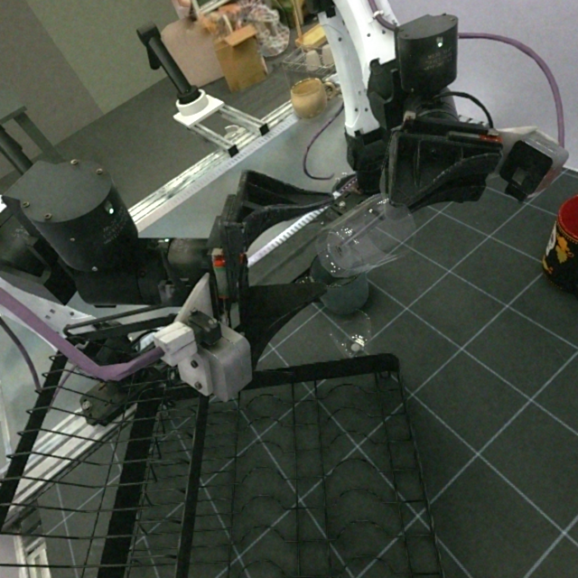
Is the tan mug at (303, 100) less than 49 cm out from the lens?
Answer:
no
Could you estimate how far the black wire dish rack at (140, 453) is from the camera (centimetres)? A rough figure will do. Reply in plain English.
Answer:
Estimated at 58 cm.
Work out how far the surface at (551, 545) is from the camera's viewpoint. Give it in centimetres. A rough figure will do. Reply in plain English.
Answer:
Somewhere near 42 cm.
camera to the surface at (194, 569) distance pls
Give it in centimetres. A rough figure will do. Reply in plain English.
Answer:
Estimated at 50 cm.
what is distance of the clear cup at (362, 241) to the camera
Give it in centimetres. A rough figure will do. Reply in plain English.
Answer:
Looks like 32 cm.
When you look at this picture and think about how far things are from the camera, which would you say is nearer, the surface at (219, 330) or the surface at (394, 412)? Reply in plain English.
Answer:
The surface at (219, 330) is closer.
